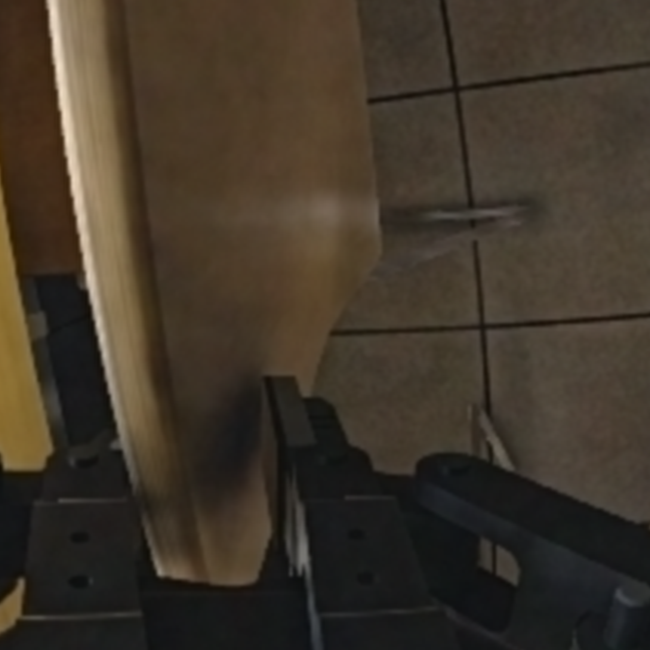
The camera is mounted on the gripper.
How far away does the brown wooden chair at [143, 140] sit from the point where this was shot? I need it in centimetres. Just the number. 8.0
How far away does the point at [522, 20] sit from the point where this was shot? I need it in centimetres. Just the number. 80.0
How far away does the point at [491, 580] sit from the point where this was shot? I need it in centimetres. Just the number. 11.5
How far away does the point at [432, 583] sit from the point where this was shot? I need it in centimetres. Just the number. 11.2
